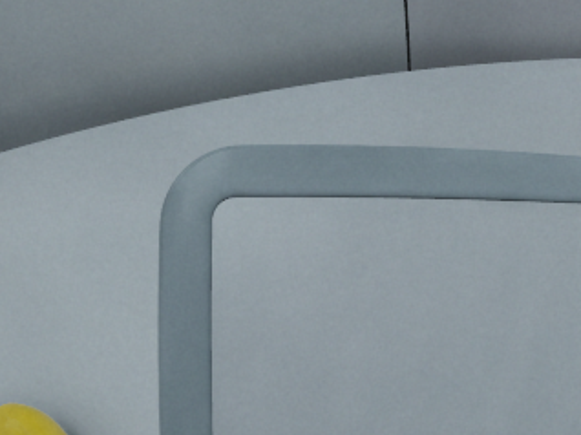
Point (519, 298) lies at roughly 79mm from the camera.
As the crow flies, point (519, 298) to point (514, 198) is 16mm.
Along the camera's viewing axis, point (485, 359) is 77mm out.
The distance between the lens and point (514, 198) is 82mm.
